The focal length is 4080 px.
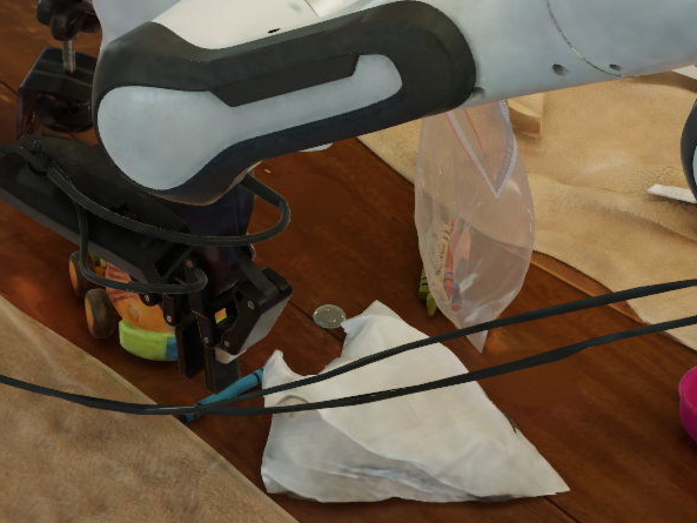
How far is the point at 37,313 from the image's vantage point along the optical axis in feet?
8.286

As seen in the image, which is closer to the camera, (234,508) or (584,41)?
(584,41)

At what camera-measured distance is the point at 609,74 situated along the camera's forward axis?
6.591 feet

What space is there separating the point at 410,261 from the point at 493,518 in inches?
9.99

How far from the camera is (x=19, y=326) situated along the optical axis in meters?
2.493

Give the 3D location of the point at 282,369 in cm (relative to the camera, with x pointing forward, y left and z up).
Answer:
(243.1, 3.9, -6.4)

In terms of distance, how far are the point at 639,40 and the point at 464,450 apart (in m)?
0.510

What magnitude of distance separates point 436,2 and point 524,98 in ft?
2.291

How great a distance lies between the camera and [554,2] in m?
1.979

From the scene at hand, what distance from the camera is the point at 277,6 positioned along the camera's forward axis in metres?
2.159

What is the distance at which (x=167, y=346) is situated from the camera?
2479 millimetres

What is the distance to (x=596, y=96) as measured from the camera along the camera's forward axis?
2735 millimetres

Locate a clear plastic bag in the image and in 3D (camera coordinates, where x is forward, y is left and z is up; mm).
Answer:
(477, 221), at (2488, -79, 24)

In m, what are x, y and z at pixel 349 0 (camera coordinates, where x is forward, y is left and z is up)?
(2.183, -0.001, 0.140)

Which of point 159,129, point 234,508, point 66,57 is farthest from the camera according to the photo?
point 66,57

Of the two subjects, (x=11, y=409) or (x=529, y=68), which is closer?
(x=529, y=68)

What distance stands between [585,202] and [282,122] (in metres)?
0.578

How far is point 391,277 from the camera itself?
8.473 ft
